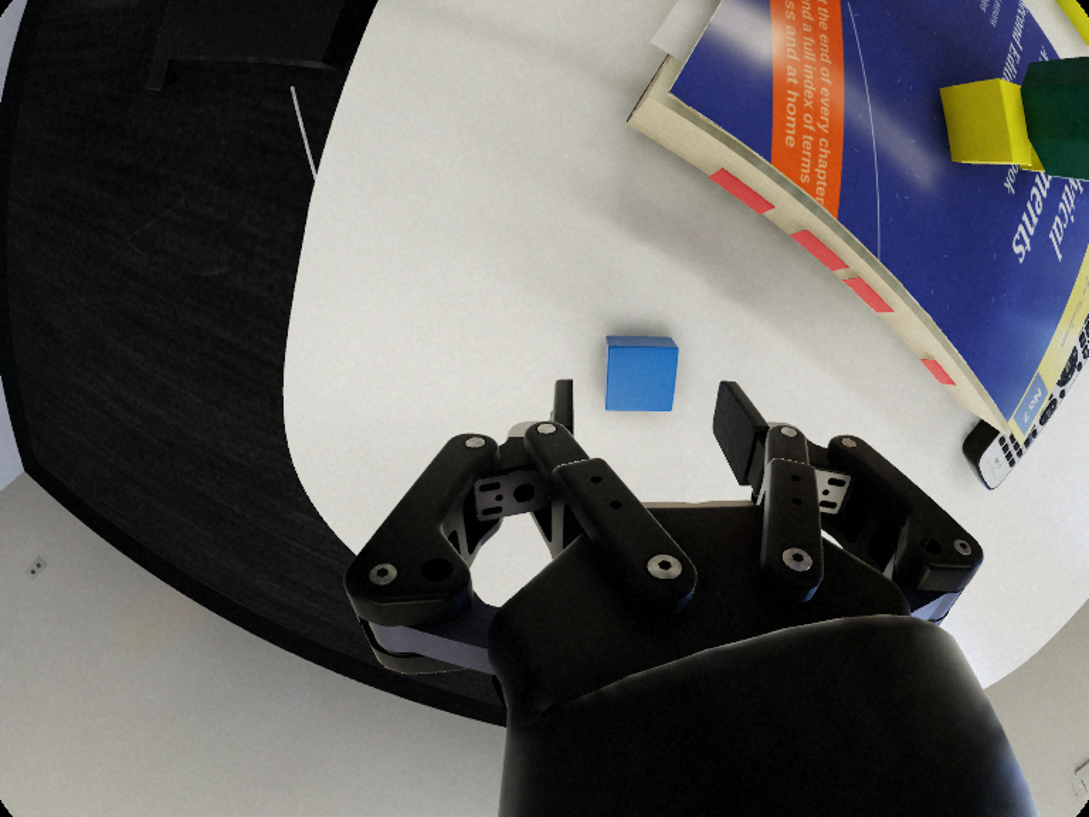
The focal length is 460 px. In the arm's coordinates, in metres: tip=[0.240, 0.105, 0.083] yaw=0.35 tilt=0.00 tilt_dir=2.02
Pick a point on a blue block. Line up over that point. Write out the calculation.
Blue block: pixel (630, 360)
Spot straight below the gripper: (637, 378)
Error right in the picture ≈ -0.004 m
Error up in the picture ≈ 0.008 m
Picture right, in the arm's axes = (cos(yaw), sin(yaw)) = (cos(0.35), sin(0.35)) = (0.939, 0.343)
Picture up, in the arm's axes = (-sin(yaw), cos(yaw)) = (-0.343, 0.939)
Move = error right * picture right + error up * picture up = -0.004 * (0.939, 0.343) + 0.008 * (-0.343, 0.939) = (-0.007, 0.006) m
New position = tip + move = (0.240, 0.105) + (-0.007, 0.006) = (0.233, 0.111) m
Distance to move = sqrt((-0.007)^2 + 0.006^2) = 0.009 m
Lined up before moving (within 0.02 m)? 0.009 < 0.02, so yes
